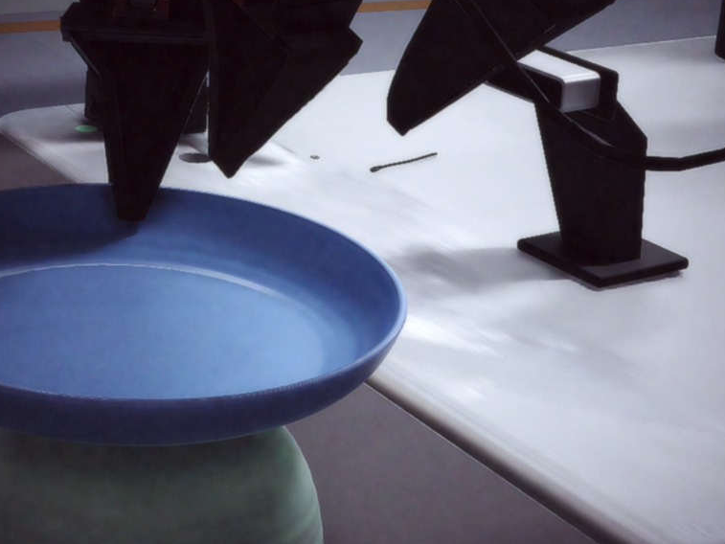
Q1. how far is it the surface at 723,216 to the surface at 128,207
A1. That's roughly 45.1 centimetres.

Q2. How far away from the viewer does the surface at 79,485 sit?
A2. Somewhere near 71.5 centimetres.

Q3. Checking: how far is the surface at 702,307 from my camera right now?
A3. Depth: 104.5 centimetres.

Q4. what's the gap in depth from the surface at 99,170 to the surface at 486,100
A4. The surface at 486,100 sits 19.2 centimetres further back.

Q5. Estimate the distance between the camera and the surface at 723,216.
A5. It's about 118.0 centimetres away.

